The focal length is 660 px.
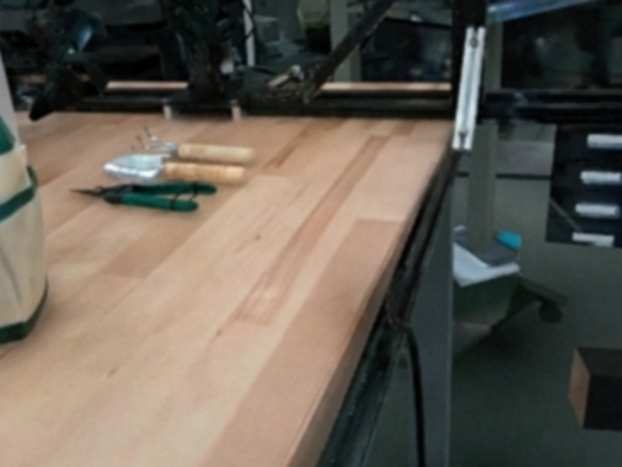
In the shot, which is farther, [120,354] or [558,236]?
[558,236]

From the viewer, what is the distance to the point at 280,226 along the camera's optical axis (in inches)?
23.89

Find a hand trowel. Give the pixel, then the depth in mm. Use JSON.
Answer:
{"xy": [179, 171], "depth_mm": 723}

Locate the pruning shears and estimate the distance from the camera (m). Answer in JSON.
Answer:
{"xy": [144, 189], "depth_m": 0.706}

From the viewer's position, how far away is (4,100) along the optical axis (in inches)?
30.86

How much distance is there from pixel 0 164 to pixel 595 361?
414mm

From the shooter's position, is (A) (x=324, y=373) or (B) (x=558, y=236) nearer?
(A) (x=324, y=373)

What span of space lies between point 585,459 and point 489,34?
104.5cm

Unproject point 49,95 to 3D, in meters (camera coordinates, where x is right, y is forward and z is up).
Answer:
(-0.341, 0.872, 0.180)

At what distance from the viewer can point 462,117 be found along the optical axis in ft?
2.478

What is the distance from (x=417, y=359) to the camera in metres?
0.412

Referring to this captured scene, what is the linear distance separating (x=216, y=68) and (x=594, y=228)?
0.545 meters

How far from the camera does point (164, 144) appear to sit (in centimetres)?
81.1

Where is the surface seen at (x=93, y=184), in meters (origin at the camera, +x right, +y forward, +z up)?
(-0.243, 0.743, 0.054)

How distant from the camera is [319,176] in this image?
2.333 ft

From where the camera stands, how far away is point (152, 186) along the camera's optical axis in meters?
0.693

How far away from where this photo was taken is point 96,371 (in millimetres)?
432

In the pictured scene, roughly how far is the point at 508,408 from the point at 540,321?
39.9cm

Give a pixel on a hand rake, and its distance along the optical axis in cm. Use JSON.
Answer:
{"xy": [228, 152], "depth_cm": 76.2}

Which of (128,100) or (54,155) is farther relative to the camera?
(128,100)
